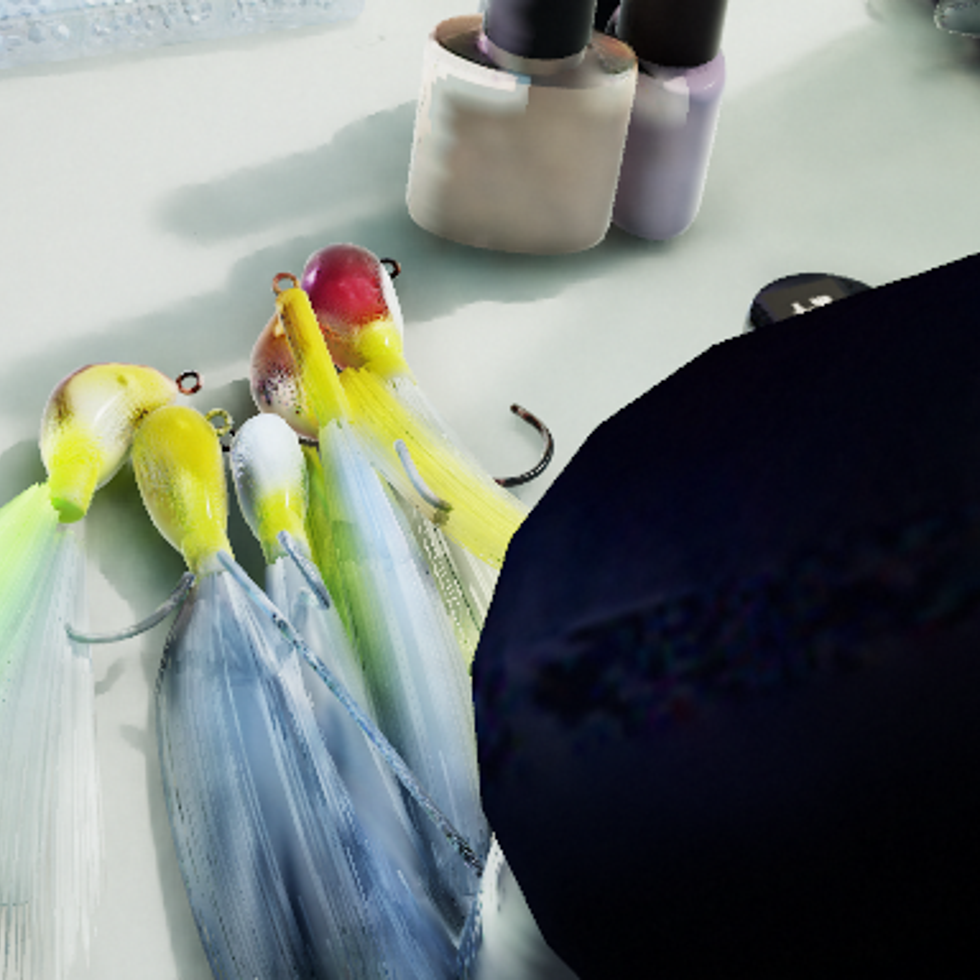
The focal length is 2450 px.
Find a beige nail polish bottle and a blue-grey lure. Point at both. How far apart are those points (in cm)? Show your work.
Beige nail polish bottle: at (516, 174), depth ≈ 40.0 cm
Blue-grey lure: at (230, 743), depth ≈ 31.4 cm
Offset in the image plane ≈ 9.0 cm
Depth offset = 40.0 - 31.4 = 8.6 cm
Total distance = sqrt(offset in the image plane^2 + depth offset^2) = sqrt(9.0^2 + 8.6^2) = 12.4 cm
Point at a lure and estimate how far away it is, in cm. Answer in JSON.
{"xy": [47, 616], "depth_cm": 33.1}
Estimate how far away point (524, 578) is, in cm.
18.0
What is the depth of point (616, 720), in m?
0.17
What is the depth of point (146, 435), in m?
0.35
